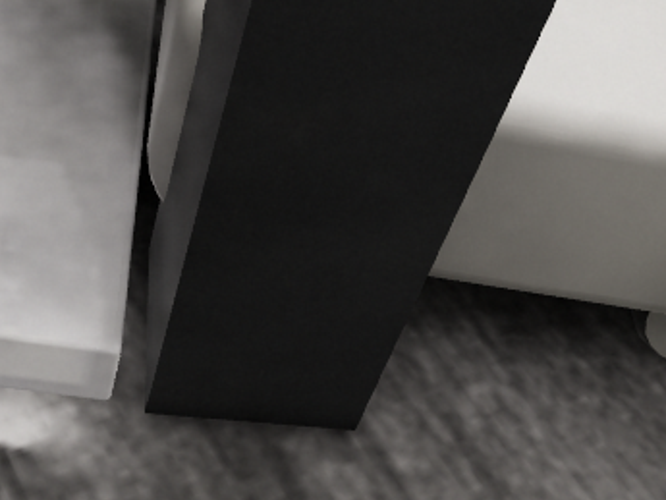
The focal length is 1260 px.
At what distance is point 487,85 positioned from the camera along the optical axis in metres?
0.625

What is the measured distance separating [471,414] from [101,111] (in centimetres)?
34.0

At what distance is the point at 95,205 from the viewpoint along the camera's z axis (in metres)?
0.847

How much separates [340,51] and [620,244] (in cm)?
31.6

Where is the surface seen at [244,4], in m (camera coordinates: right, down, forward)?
(-0.042, -0.116, 0.594)

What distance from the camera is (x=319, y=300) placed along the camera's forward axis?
740 mm

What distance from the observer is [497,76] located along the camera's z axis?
0.620 metres

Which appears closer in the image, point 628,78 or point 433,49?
point 433,49

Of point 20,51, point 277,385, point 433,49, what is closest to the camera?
point 433,49

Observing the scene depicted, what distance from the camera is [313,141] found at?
25.34 inches

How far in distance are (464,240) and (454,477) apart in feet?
0.512

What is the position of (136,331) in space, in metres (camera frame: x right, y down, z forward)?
(-0.133, 0.055, 0.856)

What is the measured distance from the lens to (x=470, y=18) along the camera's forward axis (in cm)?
59.2

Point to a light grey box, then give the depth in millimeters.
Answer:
[29,190], 841 millimeters

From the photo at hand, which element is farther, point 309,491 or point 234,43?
point 309,491

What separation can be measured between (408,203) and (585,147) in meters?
0.151

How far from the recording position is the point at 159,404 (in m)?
0.807

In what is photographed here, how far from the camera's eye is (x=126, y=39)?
0.969 metres
